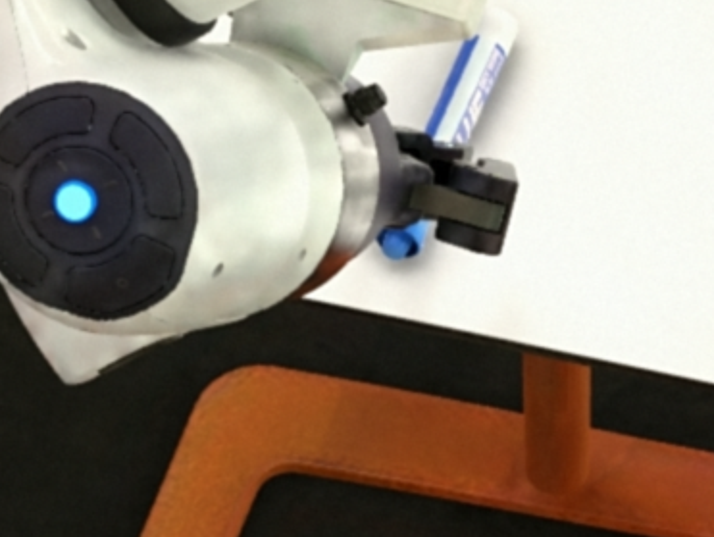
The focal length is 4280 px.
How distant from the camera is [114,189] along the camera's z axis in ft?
4.03

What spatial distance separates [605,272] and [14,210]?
1.420 ft

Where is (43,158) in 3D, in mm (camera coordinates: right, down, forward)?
(-90, -32, 1234)

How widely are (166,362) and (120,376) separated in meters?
0.03

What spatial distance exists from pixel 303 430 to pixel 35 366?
6.18 inches

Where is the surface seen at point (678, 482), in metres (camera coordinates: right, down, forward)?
(0.173, 0.115, 2.308)

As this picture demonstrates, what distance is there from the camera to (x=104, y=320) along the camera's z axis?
124.5 centimetres

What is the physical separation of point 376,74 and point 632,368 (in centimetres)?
17.0

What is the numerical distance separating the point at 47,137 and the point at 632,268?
0.45 metres

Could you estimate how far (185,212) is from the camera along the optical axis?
1.23 metres

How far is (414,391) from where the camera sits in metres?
2.35

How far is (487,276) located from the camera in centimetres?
162.5

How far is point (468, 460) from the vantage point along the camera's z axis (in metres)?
2.32

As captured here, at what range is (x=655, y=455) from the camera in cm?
231.8

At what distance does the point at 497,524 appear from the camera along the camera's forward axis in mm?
2304

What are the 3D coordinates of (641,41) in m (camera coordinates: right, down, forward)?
(0.113, -0.090, 1.693)

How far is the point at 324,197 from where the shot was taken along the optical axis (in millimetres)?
1332
